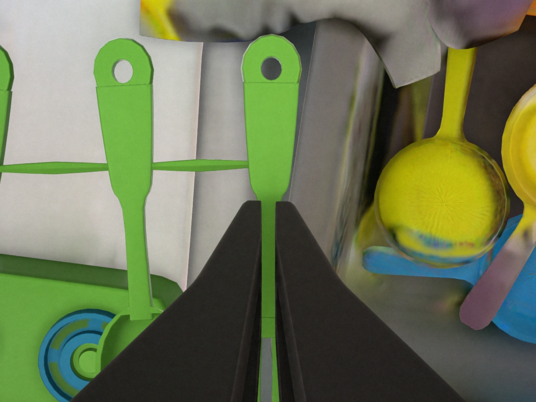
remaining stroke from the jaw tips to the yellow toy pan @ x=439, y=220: 0.051 metres
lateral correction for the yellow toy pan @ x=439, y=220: right
